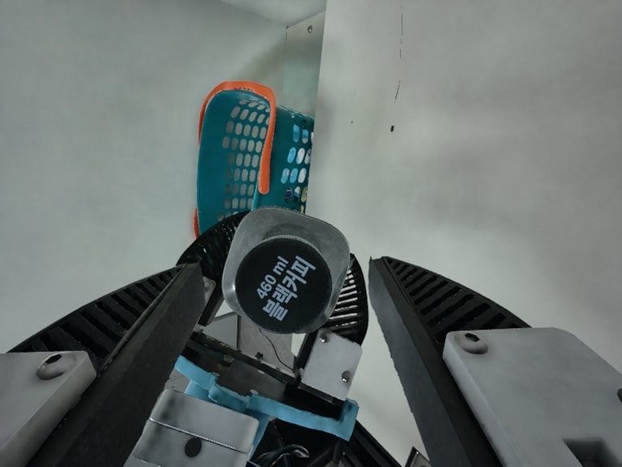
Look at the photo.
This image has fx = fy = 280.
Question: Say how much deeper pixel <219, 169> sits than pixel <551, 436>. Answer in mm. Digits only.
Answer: 539

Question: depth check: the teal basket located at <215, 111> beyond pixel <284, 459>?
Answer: Yes.

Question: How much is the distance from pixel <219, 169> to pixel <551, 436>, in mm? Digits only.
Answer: 612

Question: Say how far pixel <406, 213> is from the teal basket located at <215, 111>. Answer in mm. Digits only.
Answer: 429

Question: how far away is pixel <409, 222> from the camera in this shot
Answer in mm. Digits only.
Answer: 285

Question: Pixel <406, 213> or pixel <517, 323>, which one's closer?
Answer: pixel <517, 323>

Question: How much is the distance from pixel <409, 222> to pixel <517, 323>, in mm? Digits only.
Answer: 209

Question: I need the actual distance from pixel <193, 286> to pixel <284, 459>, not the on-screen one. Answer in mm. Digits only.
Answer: 353

